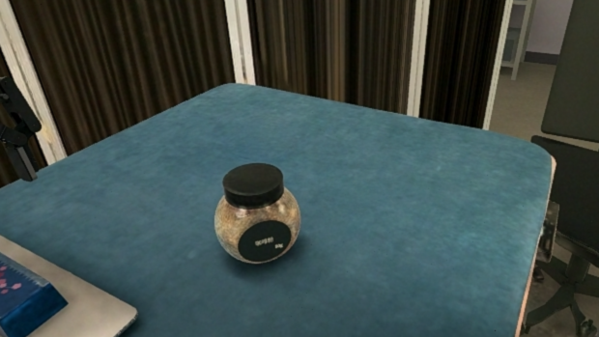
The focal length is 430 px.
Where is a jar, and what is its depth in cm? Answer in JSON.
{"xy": [275, 233], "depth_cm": 46.6}
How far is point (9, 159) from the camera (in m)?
1.122
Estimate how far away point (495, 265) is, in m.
0.478
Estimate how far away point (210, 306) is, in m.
0.438
